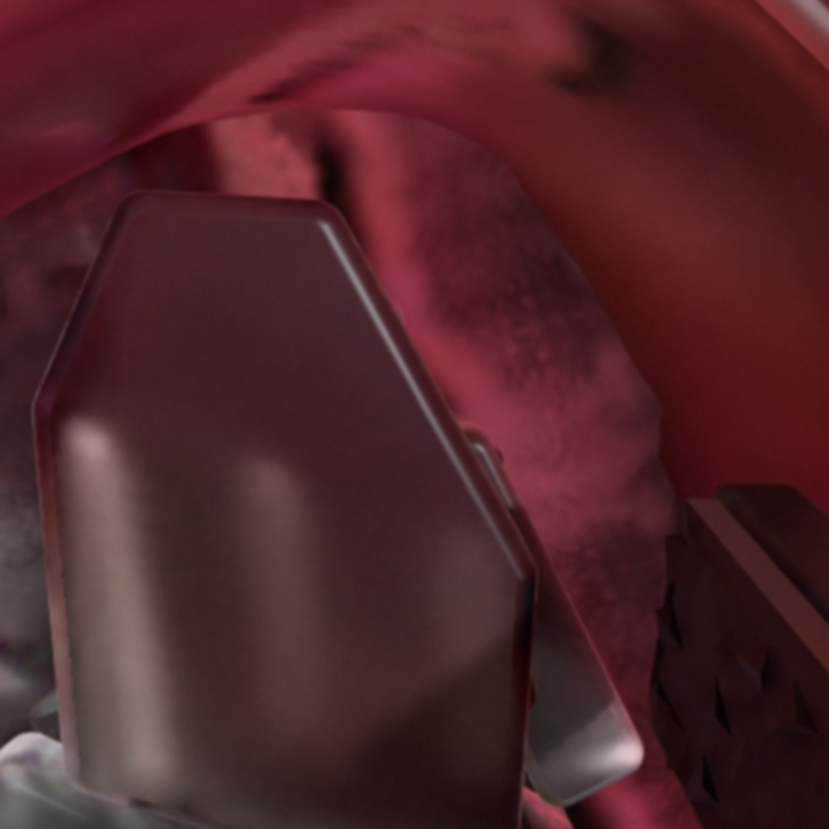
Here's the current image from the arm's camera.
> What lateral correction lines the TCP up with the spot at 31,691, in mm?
left: 26
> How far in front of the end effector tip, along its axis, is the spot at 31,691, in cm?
2.8
